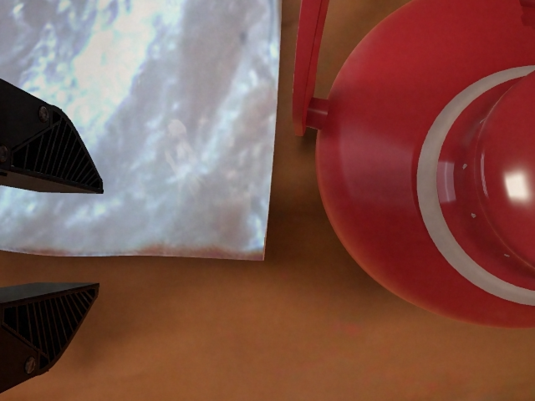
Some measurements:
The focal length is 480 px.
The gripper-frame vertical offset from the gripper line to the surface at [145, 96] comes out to 6.5 cm up.
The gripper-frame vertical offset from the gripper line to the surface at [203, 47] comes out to 8.6 cm up.
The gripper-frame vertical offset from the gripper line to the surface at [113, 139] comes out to 4.7 cm up.
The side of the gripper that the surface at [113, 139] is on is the right.
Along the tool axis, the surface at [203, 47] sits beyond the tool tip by 0.9 cm.
